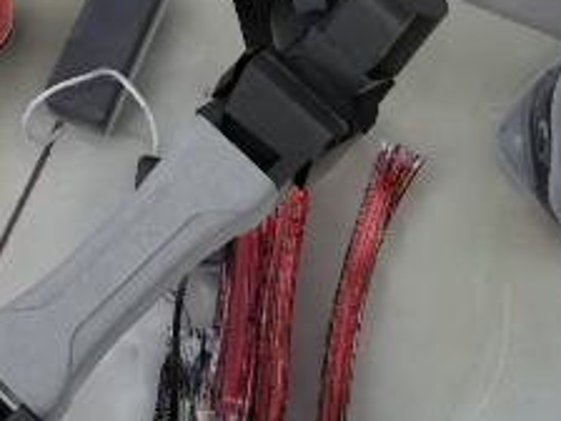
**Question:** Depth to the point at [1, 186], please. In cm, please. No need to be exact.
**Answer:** Approximately 110 centimetres

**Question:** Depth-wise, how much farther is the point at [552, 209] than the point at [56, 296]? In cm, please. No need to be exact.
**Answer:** Approximately 31 centimetres

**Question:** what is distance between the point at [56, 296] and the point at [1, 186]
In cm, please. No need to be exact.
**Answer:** Approximately 37 centimetres

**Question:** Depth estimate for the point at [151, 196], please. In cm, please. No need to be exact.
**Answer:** Approximately 78 centimetres

